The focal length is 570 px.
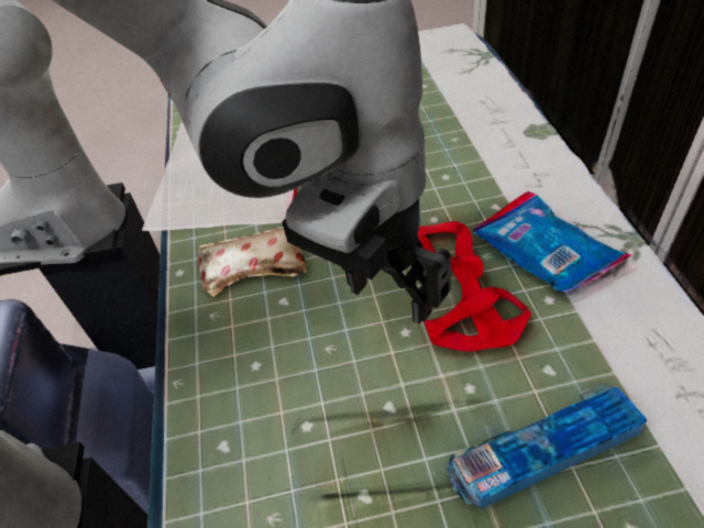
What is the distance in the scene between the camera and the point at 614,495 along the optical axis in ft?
1.96

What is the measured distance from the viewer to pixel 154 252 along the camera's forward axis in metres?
1.10

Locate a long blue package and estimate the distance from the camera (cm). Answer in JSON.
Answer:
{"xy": [608, 411], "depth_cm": 61.8}

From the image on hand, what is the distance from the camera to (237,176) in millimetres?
384

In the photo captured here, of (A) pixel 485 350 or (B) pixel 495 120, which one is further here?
(B) pixel 495 120

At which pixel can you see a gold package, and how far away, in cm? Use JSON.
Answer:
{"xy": [233, 262], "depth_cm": 84.6}

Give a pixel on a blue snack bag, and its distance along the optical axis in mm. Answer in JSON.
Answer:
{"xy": [538, 249], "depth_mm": 797}

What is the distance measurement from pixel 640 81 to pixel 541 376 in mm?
1244

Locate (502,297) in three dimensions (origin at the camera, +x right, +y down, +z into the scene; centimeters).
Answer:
(20.4, 4.6, 77.7)

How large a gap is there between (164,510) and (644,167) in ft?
4.65

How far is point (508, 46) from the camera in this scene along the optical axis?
5.769 ft

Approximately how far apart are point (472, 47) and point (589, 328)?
766mm

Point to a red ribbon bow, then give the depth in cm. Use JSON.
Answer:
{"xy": [506, 331], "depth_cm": 73.1}

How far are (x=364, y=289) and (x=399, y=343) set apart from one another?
0.10 metres

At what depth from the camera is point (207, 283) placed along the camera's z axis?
0.83 meters

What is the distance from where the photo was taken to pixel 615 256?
79.7 cm

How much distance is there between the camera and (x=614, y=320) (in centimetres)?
74.3

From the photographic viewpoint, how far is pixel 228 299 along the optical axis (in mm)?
825

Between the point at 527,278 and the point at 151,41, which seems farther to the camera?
the point at 527,278

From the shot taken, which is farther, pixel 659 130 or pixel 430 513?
pixel 659 130

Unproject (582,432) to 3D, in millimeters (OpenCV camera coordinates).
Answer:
(244, 179, 605)
